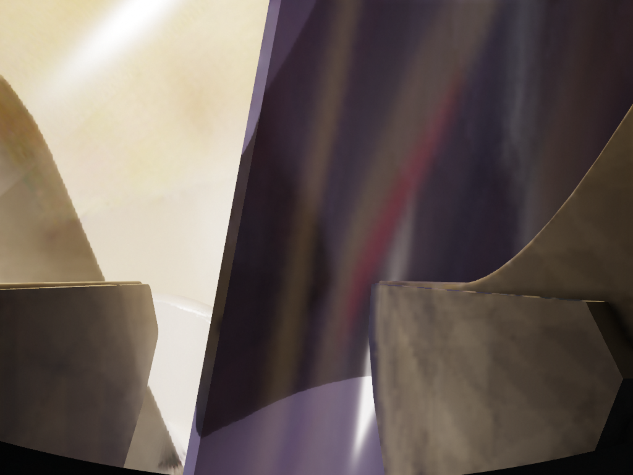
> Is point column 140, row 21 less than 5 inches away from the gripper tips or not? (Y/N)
Y.
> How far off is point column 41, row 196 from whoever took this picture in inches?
7.7
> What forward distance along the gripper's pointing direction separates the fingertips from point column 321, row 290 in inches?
0.6
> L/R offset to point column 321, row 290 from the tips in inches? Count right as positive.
0.4
